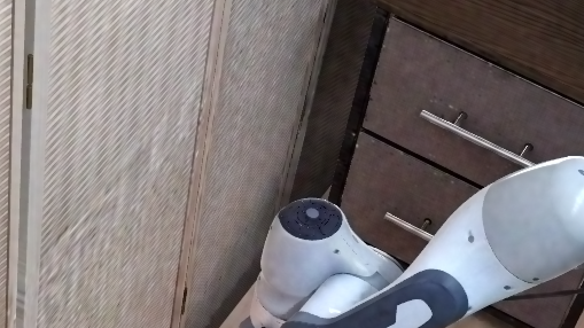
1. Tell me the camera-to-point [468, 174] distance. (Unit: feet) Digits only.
6.3
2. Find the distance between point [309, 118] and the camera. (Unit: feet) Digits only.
7.3
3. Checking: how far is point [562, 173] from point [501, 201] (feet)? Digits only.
0.2
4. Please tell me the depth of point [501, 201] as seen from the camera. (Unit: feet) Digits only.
4.3
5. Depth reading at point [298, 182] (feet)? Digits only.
7.7
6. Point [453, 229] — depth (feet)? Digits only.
4.5
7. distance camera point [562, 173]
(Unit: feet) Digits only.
4.2
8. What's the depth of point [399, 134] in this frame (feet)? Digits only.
6.3
